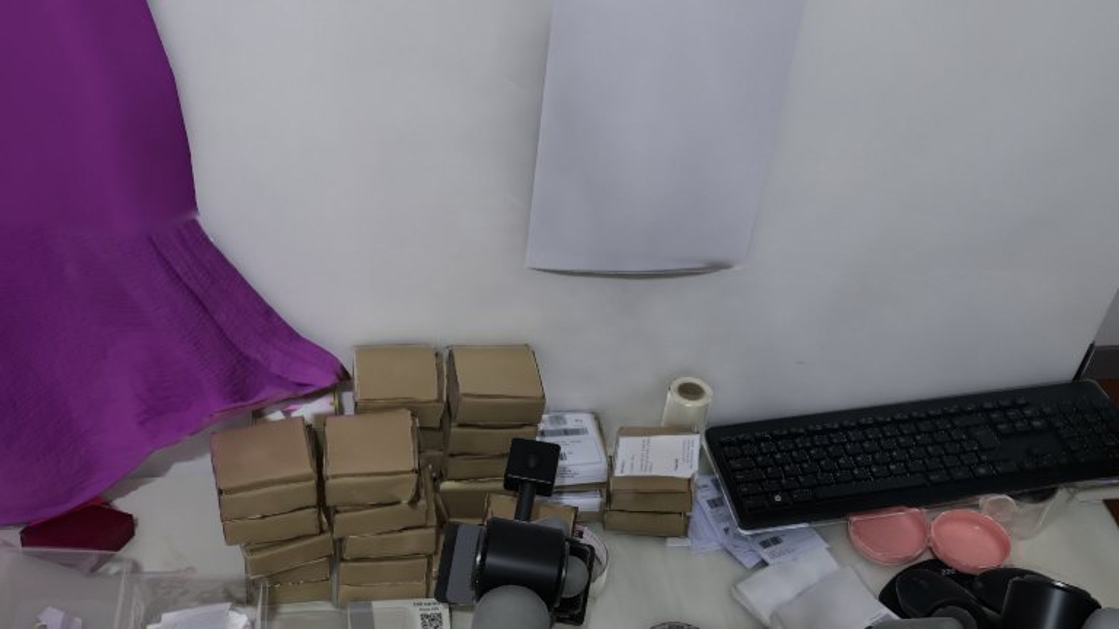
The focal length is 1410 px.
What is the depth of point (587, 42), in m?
1.133
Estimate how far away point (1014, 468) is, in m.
1.401
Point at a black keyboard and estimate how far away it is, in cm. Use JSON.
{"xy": [965, 449], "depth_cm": 142.6}
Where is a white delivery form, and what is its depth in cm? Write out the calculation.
Location: (673, 457)
Endpoints: (617, 455), (699, 455)
Size in pixels = 699 - 617 = 82 px
Real size: about 7.8 cm
Distance = focal length * real size / size in pixels = 1410 * 7.8 / 82 = 134.1 cm
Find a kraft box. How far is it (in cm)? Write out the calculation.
Location: (350, 472)
Endpoints: (323, 460), (418, 455)
Size in pixels = sqrt((418 - 323)^2 + (460 - 455)^2) = 95 px
Real size: about 7.9 cm
Distance = focal length * real size / size in pixels = 1410 * 7.9 / 95 = 117.3 cm
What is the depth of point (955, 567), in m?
1.377
